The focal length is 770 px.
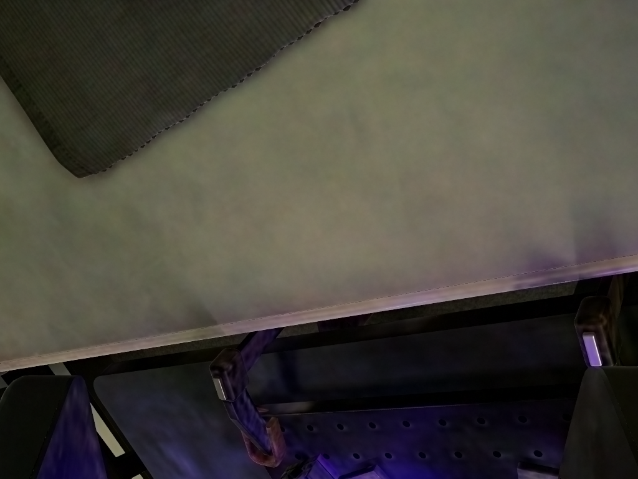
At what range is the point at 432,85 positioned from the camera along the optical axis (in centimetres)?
33.6

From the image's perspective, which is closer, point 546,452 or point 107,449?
point 546,452

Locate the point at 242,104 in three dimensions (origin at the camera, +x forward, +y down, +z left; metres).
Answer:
(0.389, -0.068, 0.039)

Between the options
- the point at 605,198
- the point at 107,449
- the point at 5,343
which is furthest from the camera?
the point at 107,449

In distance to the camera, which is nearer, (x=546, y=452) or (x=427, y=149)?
(x=427, y=149)

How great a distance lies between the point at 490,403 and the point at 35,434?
1.289 ft

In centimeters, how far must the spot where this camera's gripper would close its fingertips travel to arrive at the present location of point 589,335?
28.3

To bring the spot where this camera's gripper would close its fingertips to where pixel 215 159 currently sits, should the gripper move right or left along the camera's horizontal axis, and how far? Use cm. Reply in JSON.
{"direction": "left", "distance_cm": 5.8}

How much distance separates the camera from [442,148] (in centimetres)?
35.0

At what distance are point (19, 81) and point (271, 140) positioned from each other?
0.17 m

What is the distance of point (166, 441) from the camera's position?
2.090 feet

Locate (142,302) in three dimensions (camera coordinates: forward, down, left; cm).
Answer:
(51.1, 4.2, 11.7)

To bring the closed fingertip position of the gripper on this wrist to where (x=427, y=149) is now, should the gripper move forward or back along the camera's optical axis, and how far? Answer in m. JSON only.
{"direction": "forward", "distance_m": 0.270}

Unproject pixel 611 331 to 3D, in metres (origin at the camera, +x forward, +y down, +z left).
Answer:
(0.346, 0.041, -0.132)

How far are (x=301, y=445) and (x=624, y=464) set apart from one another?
485mm

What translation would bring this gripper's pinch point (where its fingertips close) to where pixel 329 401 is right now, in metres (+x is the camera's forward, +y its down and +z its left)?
(0.428, 0.089, -0.005)

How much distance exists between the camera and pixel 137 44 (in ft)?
1.30

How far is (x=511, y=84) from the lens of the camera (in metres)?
0.32

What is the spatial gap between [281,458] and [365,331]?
0.12 meters

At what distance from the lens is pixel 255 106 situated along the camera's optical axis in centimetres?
38.6

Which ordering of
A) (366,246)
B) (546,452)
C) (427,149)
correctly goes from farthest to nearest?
1. (546,452)
2. (366,246)
3. (427,149)

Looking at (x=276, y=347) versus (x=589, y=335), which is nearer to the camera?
(x=589, y=335)

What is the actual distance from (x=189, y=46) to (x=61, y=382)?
0.33 metres

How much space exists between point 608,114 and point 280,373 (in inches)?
11.64

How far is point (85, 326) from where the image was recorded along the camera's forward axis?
1.830 feet

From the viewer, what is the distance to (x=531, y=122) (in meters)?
0.32

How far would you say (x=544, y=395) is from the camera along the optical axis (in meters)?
0.42
